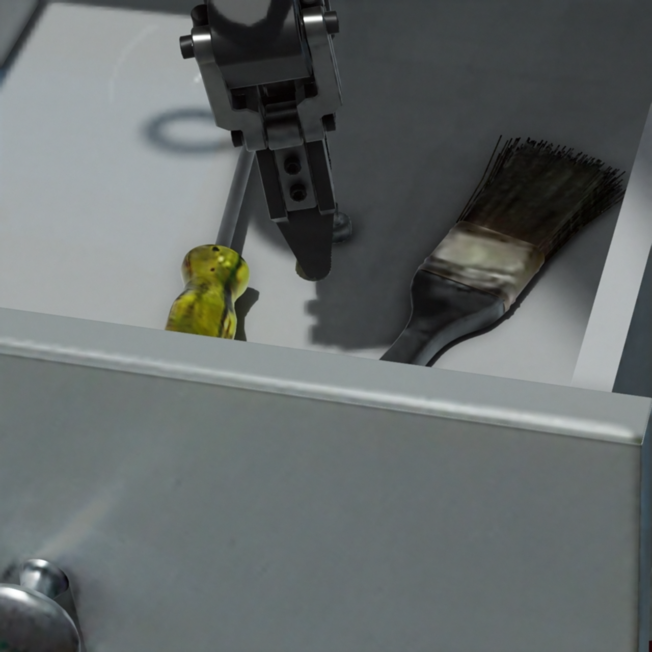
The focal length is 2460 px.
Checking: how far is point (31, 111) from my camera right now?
Approx. 35.1 inches.
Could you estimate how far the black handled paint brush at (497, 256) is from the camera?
Approx. 31.6 inches.
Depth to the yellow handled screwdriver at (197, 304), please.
Approx. 30.5 inches.
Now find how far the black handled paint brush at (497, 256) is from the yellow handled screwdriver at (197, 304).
Approx. 4.0 inches.
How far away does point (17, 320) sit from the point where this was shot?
Approx. 23.3 inches.
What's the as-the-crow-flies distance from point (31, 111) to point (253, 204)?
Approx. 4.0 inches.
